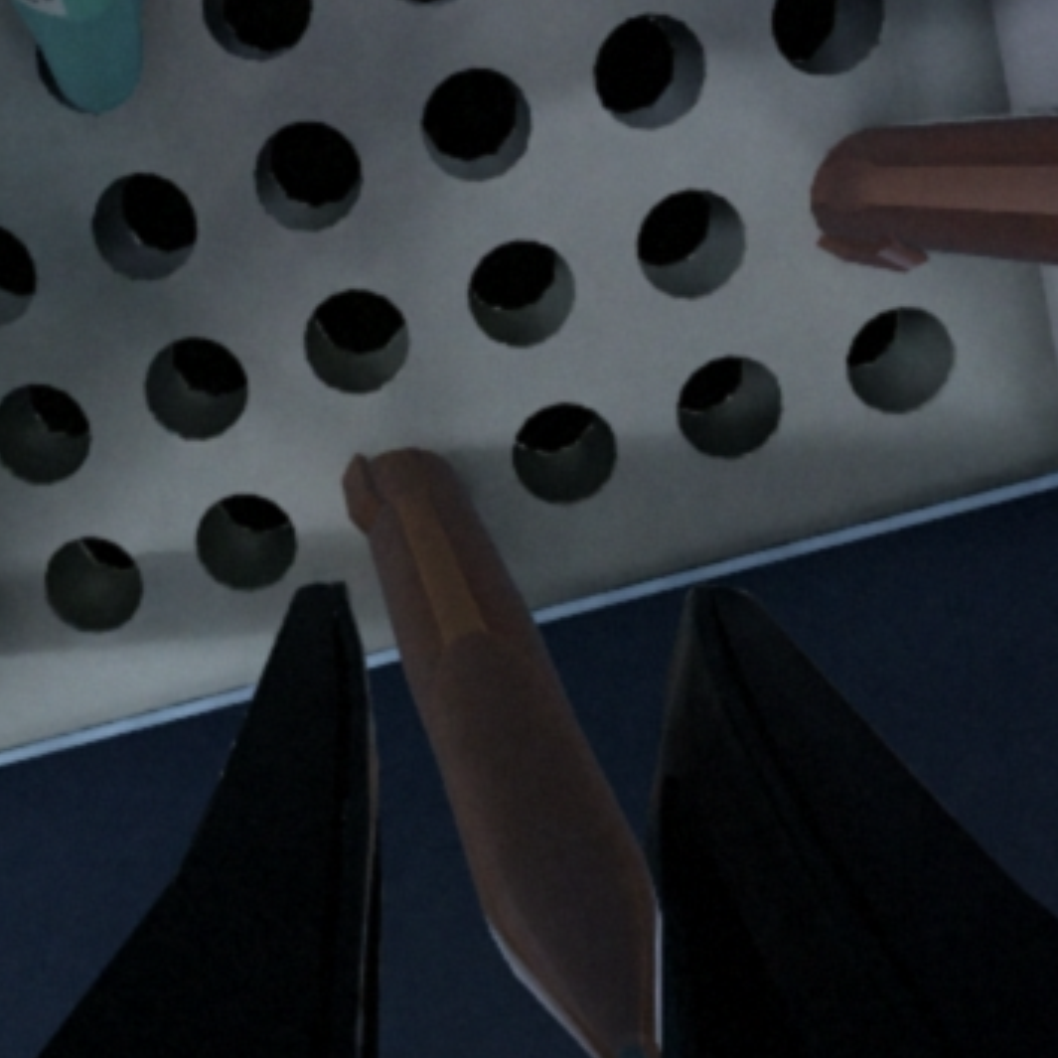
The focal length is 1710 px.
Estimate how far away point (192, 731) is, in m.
0.23
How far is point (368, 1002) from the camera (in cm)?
10.4
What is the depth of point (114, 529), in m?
0.19
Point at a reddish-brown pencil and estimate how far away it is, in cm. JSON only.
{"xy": [979, 204], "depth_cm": 13.2}
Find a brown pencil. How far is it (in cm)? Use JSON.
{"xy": [481, 639], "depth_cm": 12.4}
